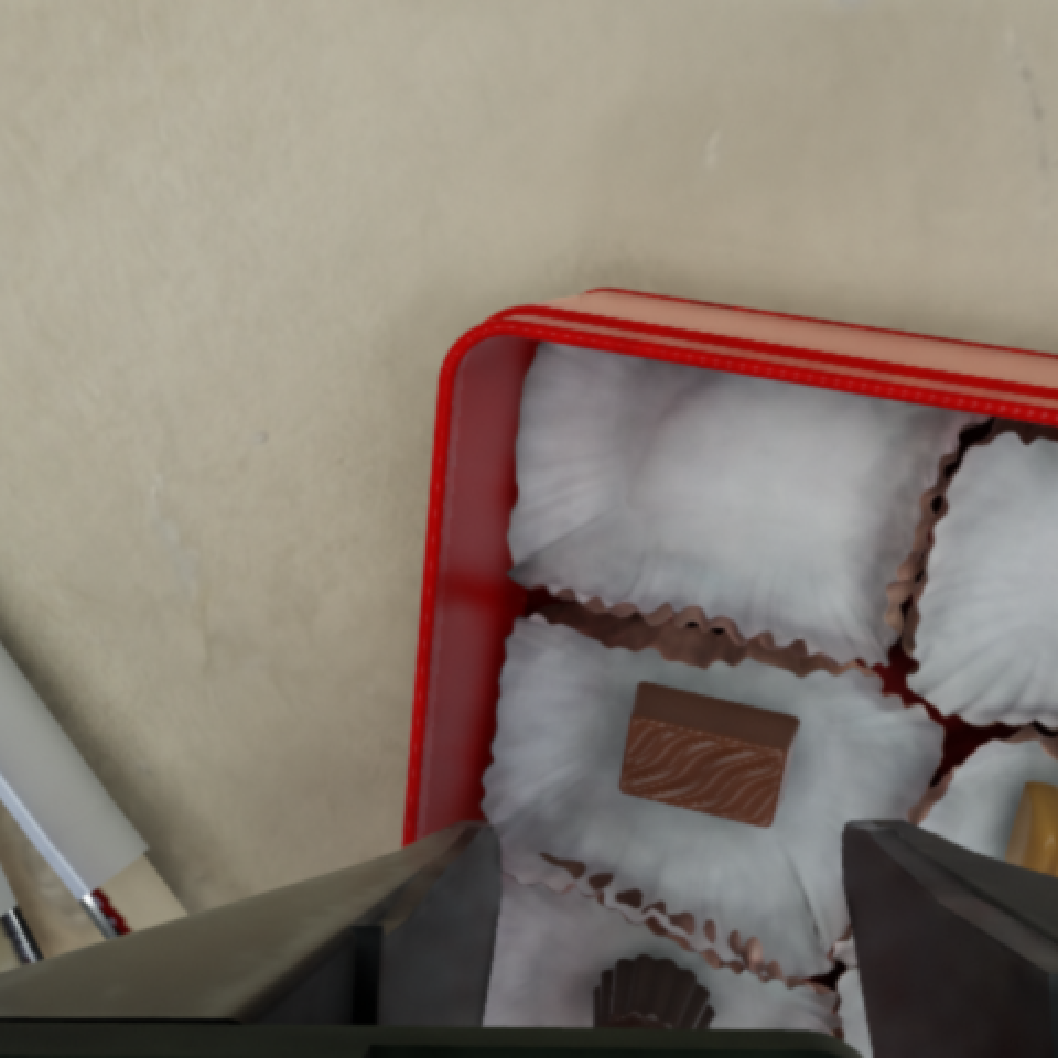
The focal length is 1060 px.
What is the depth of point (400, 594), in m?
0.238
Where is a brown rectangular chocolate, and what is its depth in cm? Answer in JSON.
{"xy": [752, 772], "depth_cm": 21.4}
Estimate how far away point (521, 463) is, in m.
0.202
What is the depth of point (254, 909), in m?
0.090
